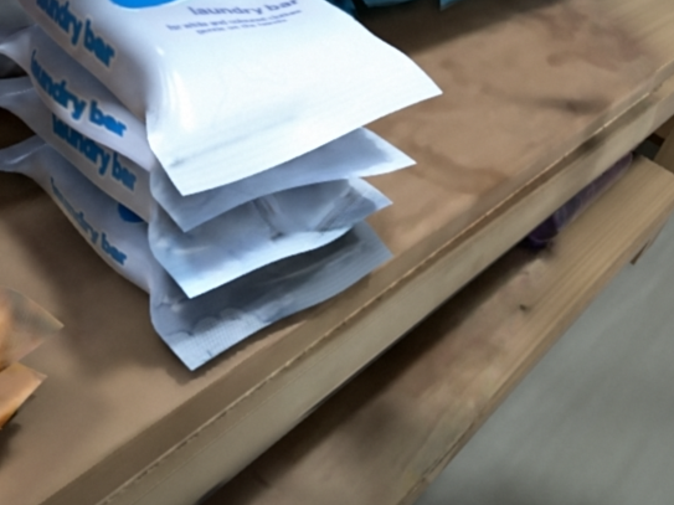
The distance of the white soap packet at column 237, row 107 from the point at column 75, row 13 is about 6 cm.
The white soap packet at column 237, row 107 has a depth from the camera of 19 cm.
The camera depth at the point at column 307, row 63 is 21 cm.
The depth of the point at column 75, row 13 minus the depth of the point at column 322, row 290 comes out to -6 cm.
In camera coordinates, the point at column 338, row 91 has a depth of 20 cm.
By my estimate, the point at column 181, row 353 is 23 cm from the camera.
